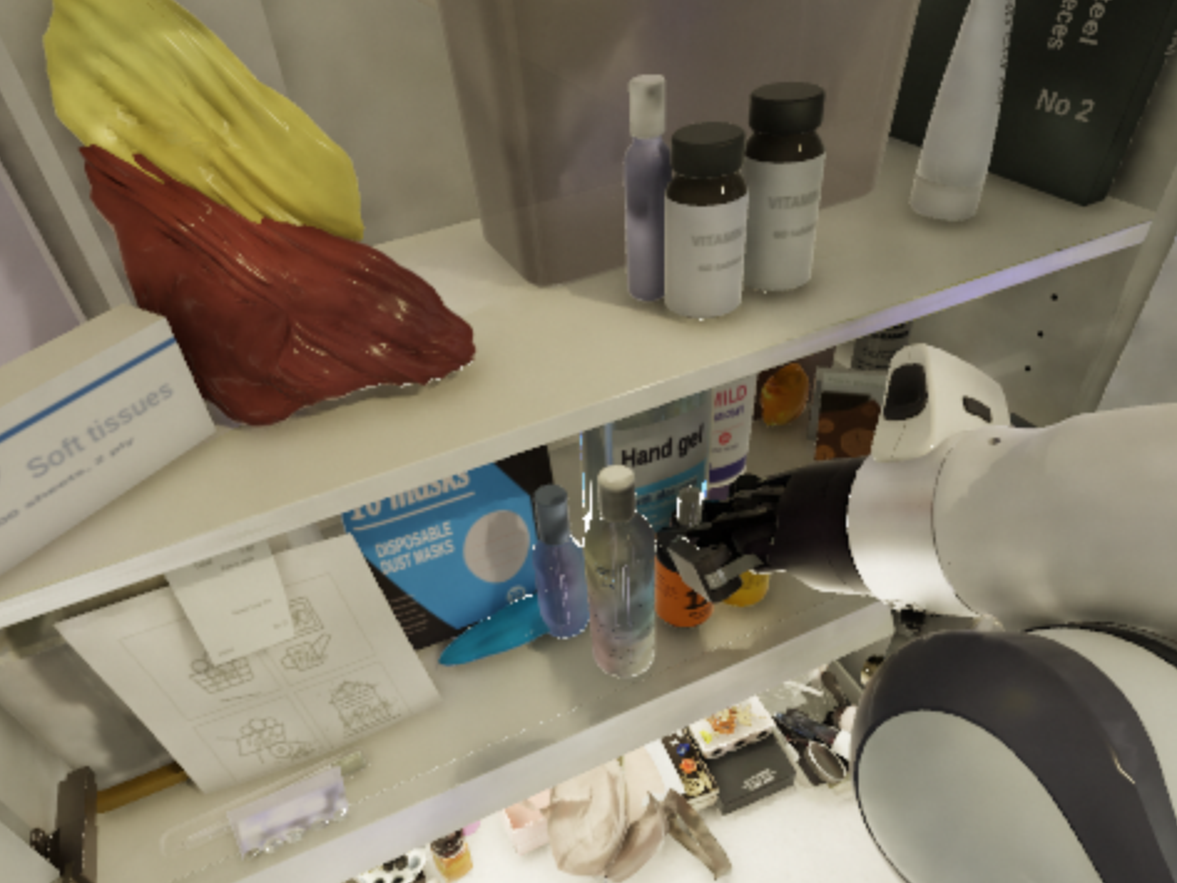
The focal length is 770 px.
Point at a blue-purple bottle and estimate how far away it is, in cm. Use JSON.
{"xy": [556, 580], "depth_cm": 55.6}
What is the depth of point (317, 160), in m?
0.37
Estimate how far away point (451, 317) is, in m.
0.42
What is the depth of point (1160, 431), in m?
0.27
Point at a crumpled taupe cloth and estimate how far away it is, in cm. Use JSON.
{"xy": [618, 844], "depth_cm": 88.1}
